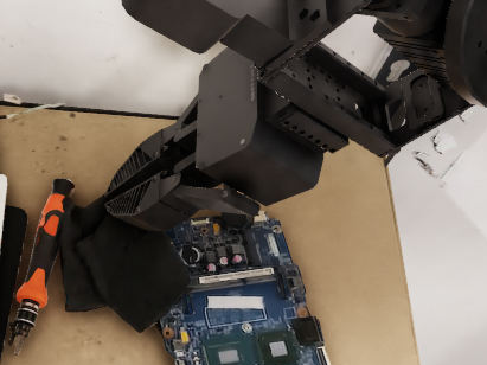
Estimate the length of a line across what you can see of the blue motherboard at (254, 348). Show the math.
Physical size ≈ 10.8 cm
Edges: (163, 337), (328, 357)
Size in pixels = √((328 − 163)² + (357 − 337)²) = 166 px
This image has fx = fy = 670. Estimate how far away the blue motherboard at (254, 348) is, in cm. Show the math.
Depth = focal length × physical size / size in pixels = 670 × 10.8 / 166 = 43.6 cm
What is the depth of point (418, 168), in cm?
60.5
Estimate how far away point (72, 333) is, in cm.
44.2
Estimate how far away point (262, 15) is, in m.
0.289
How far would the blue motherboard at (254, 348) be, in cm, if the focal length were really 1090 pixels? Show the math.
Depth = focal length × physical size / size in pixels = 1090 × 10.8 / 166 = 70.9 cm
